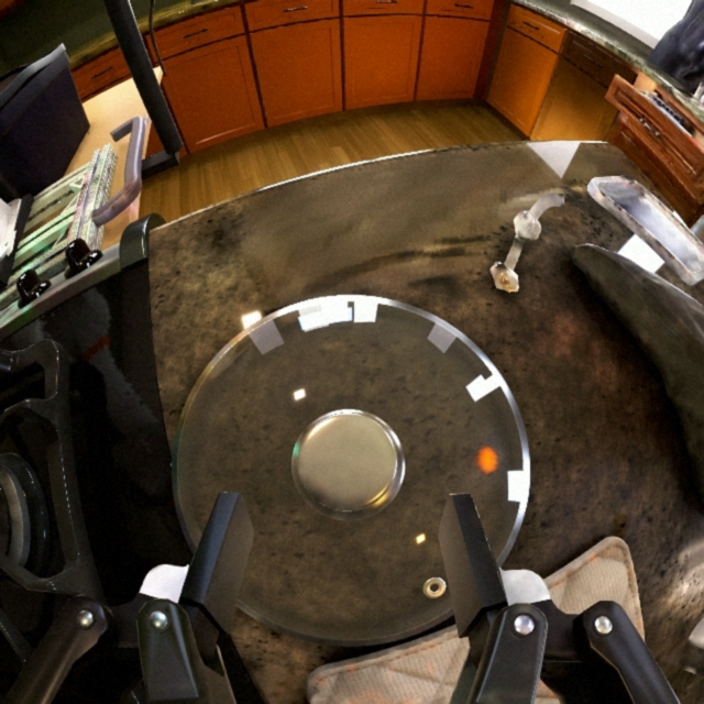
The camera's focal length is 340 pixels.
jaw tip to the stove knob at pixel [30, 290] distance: 36 centimeters
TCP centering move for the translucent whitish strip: 13 centimeters to the right; 8 centimeters up
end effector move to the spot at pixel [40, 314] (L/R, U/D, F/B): 27 centimeters to the left; 3 centimeters up; 14 centimeters forward
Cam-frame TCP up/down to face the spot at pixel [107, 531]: Down
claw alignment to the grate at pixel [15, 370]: 24 centimeters to the left; 0 centimeters up
